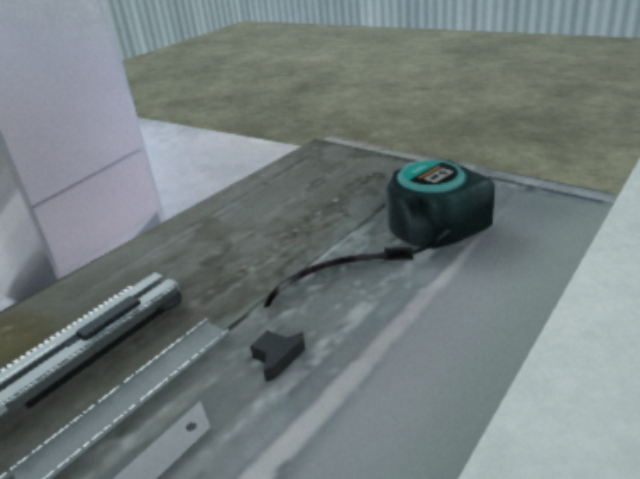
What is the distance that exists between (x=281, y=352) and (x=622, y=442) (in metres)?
0.165

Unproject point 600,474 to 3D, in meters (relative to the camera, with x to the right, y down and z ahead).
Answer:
(0.098, 0.082, 0.202)

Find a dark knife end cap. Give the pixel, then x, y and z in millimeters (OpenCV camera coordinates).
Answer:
(290, 349), at (-16, 60, 312)

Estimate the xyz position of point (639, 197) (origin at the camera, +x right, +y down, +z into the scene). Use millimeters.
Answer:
(201, -27, 359)

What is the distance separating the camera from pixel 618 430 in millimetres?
217

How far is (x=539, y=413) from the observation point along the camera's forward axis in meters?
0.227

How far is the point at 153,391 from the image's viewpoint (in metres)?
0.303

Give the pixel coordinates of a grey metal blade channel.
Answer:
(131, 390)

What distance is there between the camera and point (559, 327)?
267mm

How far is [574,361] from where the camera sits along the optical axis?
0.248 metres

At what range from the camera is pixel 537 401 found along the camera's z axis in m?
0.232

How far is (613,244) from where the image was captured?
1.045 ft

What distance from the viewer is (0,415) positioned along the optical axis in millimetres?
291
